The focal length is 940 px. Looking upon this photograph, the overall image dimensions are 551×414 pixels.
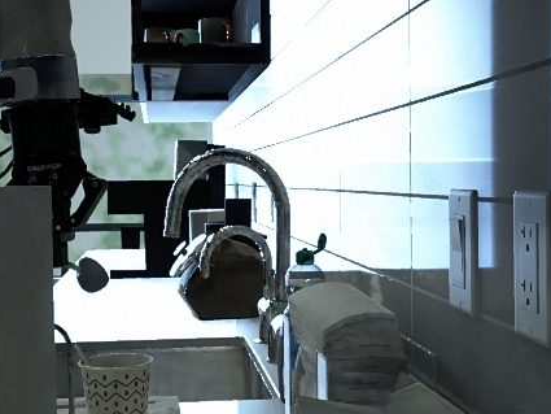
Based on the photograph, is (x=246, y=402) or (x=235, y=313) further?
(x=235, y=313)

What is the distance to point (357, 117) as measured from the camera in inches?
52.24

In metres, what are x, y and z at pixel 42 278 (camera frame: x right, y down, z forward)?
(-0.177, 0.054, 0.708)

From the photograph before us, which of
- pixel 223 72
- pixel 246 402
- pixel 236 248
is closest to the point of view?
pixel 246 402

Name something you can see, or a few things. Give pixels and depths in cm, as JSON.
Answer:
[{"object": "spoon", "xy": [87, 267], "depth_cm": 116.1}]

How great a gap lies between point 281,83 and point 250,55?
190 millimetres

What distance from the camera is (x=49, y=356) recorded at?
0.72 m

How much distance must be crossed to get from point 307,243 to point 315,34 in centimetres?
39.1

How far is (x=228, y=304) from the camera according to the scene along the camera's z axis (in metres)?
2.16

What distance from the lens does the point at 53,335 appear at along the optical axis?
0.73 m

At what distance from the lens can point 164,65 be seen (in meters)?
2.27

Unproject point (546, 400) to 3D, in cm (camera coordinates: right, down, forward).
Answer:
(20.1, 14.4, 69.8)

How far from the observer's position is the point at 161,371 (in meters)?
1.94

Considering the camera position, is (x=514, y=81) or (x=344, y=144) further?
(x=344, y=144)

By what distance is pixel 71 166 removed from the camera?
3.378 ft

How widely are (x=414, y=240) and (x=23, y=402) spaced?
0.50 m

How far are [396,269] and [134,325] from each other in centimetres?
111.6

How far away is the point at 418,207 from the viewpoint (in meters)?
1.03
